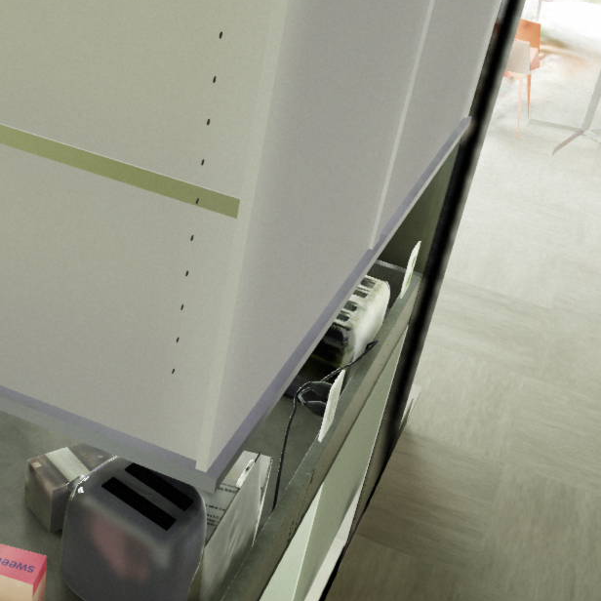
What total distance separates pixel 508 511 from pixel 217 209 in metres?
2.54

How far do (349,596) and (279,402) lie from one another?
3.285ft

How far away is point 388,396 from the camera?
257.8cm

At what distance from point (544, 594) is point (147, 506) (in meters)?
1.88

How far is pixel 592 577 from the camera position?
9.977 feet

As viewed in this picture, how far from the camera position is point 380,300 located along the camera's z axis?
81.73 inches

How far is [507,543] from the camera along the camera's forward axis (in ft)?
10.16

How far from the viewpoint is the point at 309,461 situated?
169.5 cm

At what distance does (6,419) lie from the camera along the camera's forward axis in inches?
70.94

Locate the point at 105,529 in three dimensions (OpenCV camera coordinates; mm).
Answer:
(-269, 316, 1385)

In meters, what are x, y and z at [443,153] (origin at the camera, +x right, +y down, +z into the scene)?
(0.268, -0.276, 1.972)

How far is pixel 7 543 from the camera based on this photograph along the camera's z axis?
154.1 cm

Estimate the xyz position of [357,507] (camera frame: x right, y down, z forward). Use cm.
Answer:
(15.5, 56.4, 276.5)

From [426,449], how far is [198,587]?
2.18 metres

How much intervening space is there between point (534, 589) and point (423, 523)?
1.214 ft

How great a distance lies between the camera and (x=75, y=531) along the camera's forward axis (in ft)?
4.67

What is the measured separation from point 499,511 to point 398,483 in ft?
1.06

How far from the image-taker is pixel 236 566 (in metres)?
1.48
